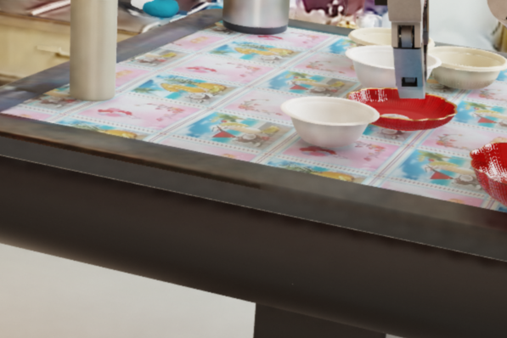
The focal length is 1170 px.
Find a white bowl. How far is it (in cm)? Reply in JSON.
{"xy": [347, 119], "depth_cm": 161.5}
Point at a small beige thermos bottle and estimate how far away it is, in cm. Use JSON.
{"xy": [97, 57], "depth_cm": 164.0}
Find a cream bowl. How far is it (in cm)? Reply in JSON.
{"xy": [482, 68], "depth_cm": 185.9}
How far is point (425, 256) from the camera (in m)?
1.358
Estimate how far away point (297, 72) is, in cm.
192.0
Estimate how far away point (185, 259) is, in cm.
147.1
